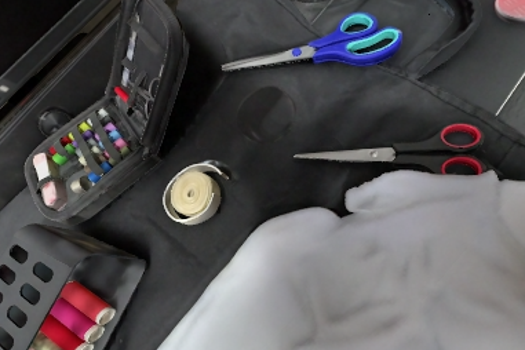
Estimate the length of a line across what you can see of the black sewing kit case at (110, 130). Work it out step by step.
Real size ≈ 23.3 cm
Edge pixels: (58, 221), (177, 16)
Size in the image = √((177 - 58)² + (221 - 16)²) = 237 px
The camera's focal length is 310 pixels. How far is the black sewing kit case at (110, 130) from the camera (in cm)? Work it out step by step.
Depth = focal length × real size / size in the image = 310 × 23.3 / 237 = 30.5 cm
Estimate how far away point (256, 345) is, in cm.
24.4
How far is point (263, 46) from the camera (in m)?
0.365
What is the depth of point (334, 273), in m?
0.254
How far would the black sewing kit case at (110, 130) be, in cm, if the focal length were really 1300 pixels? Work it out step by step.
Depth = focal length × real size / size in the image = 1300 × 23.3 / 237 = 127.8 cm
